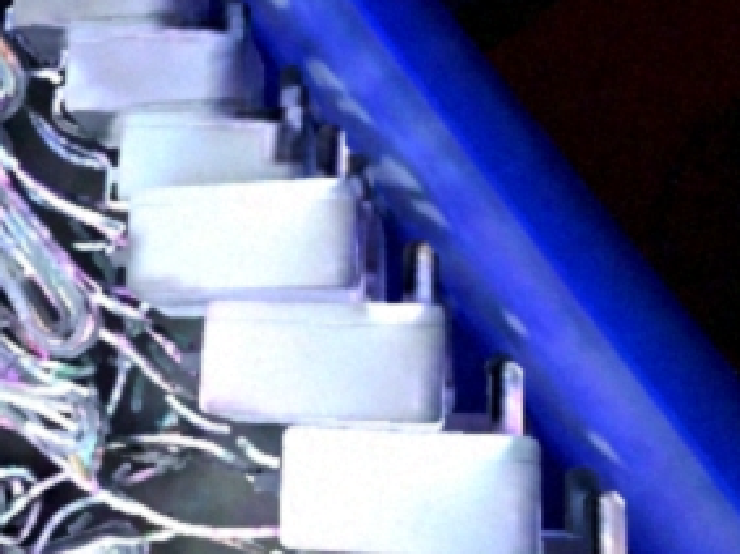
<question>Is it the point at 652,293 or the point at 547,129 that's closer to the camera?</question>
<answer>the point at 652,293</answer>
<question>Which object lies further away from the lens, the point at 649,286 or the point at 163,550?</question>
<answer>the point at 163,550</answer>
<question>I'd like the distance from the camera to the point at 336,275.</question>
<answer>about 0.212 m</answer>
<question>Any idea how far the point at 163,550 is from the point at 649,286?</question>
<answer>about 0.159 m</answer>
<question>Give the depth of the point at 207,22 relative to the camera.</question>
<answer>about 0.267 m</answer>
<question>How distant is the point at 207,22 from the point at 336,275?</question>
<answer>about 0.097 m</answer>
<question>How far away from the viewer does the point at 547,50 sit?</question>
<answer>about 0.813 m</answer>
